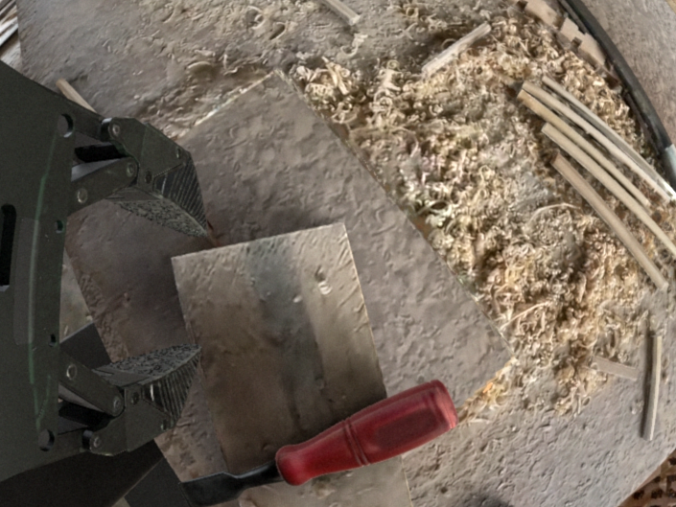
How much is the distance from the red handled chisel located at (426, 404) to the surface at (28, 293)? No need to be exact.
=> 21 cm
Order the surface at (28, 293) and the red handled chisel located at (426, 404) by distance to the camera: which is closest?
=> the surface at (28, 293)
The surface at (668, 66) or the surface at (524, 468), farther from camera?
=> the surface at (668, 66)
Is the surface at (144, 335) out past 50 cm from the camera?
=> no
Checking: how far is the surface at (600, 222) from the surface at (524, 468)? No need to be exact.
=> 22 cm
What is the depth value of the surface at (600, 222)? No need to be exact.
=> 28 cm
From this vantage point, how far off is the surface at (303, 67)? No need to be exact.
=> 28 cm
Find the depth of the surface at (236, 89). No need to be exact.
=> 29 cm
